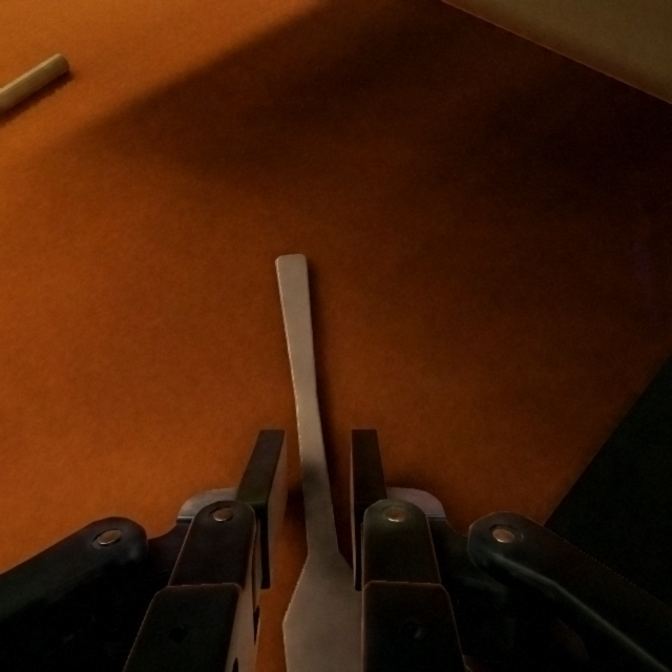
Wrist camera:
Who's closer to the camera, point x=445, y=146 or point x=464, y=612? point x=464, y=612
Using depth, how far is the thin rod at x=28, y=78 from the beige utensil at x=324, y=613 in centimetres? 26.4 cm
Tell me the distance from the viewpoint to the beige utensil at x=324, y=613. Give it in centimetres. 12.0 cm
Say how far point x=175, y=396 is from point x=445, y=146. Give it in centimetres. 15.6 cm
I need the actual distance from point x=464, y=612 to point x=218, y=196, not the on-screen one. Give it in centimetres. 17.3 cm
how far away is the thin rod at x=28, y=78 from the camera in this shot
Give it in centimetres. 23.2 cm
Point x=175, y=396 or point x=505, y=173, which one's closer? point x=175, y=396
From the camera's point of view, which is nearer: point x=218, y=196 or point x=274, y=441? point x=274, y=441
